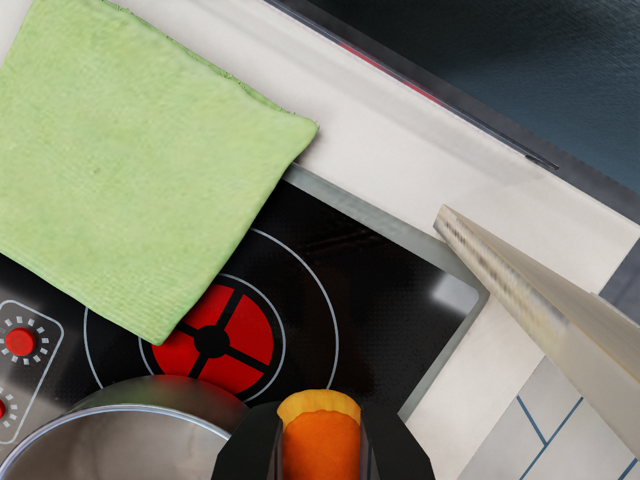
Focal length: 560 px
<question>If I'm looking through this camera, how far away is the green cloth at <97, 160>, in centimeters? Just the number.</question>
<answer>21.1</answer>
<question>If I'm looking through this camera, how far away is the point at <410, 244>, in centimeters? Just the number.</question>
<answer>22.6</answer>
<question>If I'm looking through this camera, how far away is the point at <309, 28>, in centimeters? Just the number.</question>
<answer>21.0</answer>
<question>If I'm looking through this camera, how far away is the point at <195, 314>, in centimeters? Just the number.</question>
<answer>23.6</answer>
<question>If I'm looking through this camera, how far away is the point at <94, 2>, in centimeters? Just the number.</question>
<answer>20.1</answer>
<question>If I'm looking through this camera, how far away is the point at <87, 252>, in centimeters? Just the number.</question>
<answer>22.0</answer>
